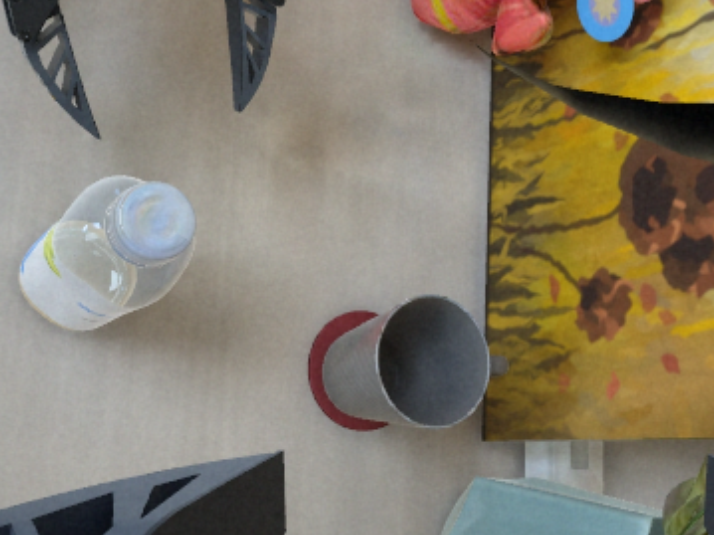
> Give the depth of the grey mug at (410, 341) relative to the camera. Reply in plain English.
Roughly 70.2 centimeters from the viewpoint.
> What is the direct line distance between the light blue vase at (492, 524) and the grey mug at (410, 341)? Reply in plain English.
Best guess: 14.2 centimeters.
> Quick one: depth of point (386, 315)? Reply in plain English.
Roughly 61.9 centimeters from the viewpoint.
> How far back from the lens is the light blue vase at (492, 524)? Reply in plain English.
The camera is 65.8 centimeters from the light blue vase at (492, 524).
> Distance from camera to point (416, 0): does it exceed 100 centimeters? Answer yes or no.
No.
